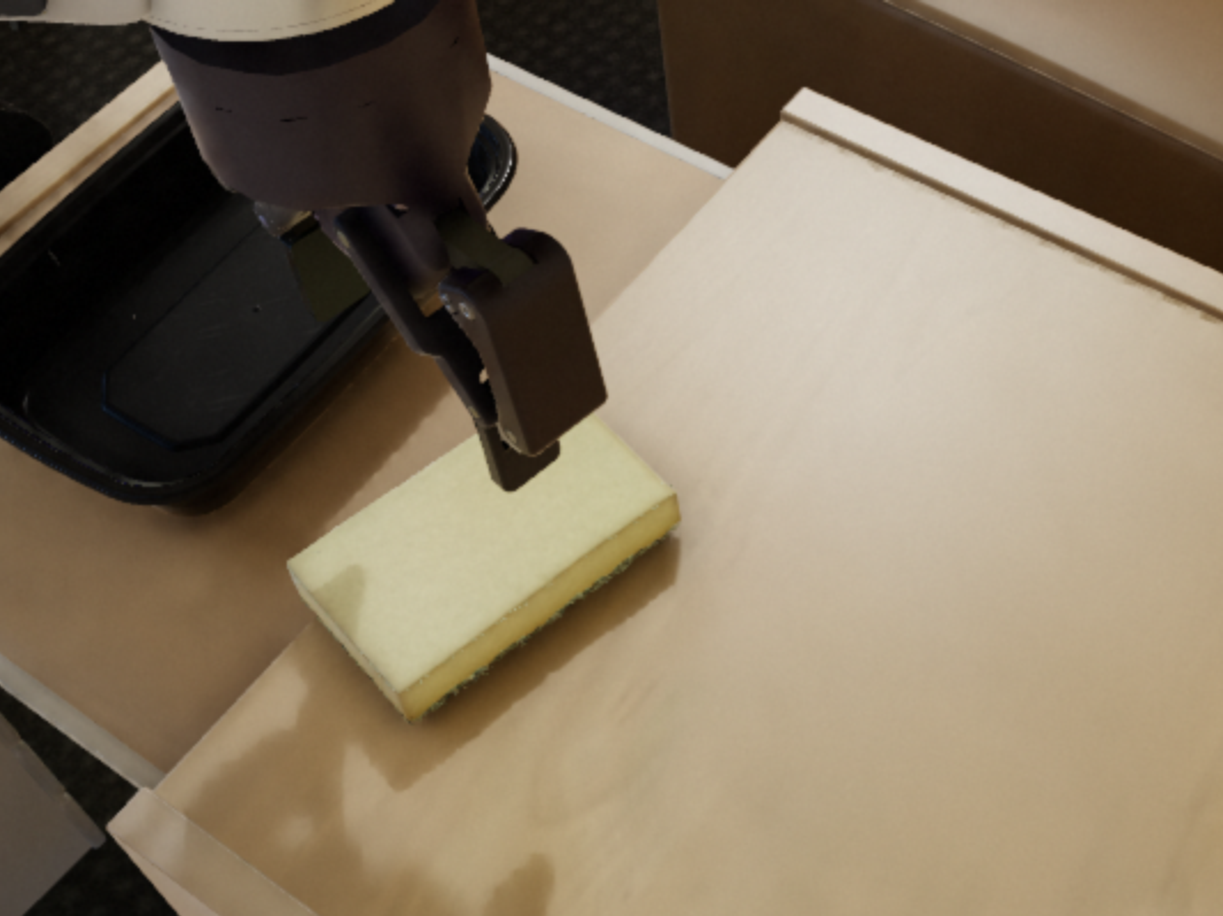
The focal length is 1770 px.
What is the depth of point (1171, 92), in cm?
77.0
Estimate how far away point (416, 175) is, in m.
0.423
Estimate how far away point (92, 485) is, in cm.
63.0
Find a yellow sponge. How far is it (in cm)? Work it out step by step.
Position in the image: (460, 533)
Endpoints: (344, 649), (622, 441)
Apparent size = √((622 - 344)² + (649 - 441)²) = 347 px
Actual size ≈ 11.6 cm
Distance = focal length · actual size / apparent size = 1770 · 11.6 / 347 = 59.2 cm
